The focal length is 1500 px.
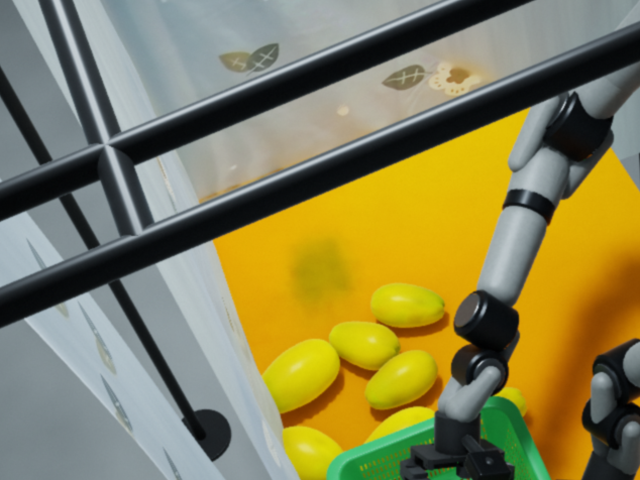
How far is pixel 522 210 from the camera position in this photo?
1.863 m

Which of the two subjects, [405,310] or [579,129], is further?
[405,310]

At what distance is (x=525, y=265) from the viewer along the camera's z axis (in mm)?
1847

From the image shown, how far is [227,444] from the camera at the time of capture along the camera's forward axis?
2.972 meters

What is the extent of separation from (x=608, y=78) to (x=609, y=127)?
0.222 ft

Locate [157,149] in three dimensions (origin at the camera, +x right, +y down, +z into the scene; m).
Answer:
(-0.089, -0.049, 0.822)

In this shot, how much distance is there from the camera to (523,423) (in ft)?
6.310

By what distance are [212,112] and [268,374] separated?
50.95 inches

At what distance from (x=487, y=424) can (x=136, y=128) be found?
1.226 meters

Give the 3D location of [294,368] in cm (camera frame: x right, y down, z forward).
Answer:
(-3.6, 17.8, 207.7)

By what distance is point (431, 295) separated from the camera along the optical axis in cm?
213.3

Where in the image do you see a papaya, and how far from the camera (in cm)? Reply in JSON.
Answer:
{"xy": [392, 309], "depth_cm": 212.7}

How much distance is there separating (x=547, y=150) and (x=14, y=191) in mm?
1169

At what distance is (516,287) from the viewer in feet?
6.027

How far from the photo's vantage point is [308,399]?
2.093 metres

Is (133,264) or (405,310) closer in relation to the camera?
(133,264)

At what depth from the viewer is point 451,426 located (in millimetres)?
1819
